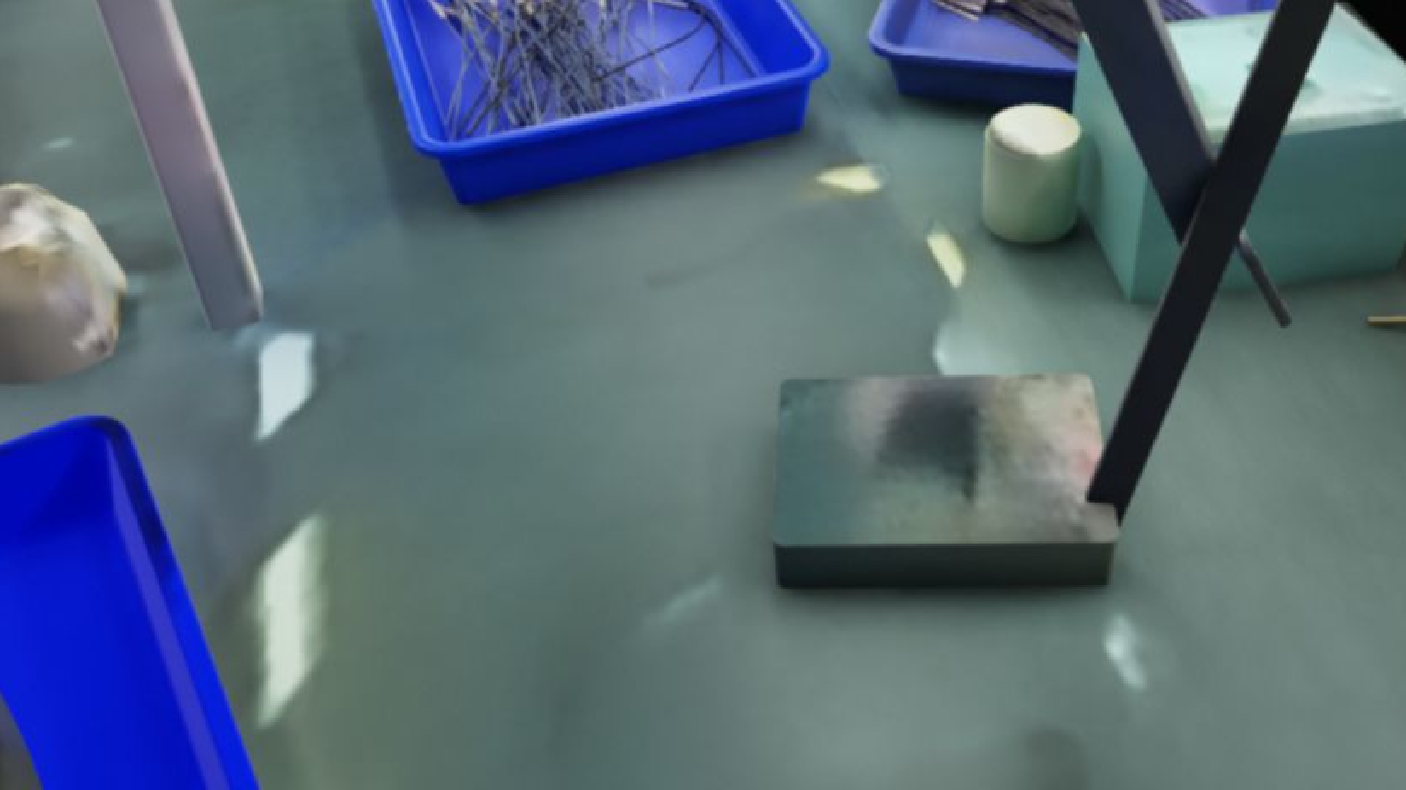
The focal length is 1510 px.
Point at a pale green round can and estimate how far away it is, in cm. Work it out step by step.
Pixel: (1021, 157)
Opposite edges: (1029, 243), (1035, 104)
Span in the image = sqrt((1035 - 1029)**2 + (243 - 104)**2) = 139 px
True span ~ 8.1 cm
Depth = focal length * true span / span in the image = 1510 * 8.1 / 139 = 88.0 cm
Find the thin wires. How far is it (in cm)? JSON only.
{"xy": [565, 40], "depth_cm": 106.1}
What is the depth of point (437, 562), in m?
0.714
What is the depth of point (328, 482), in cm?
75.8
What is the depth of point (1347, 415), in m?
0.764
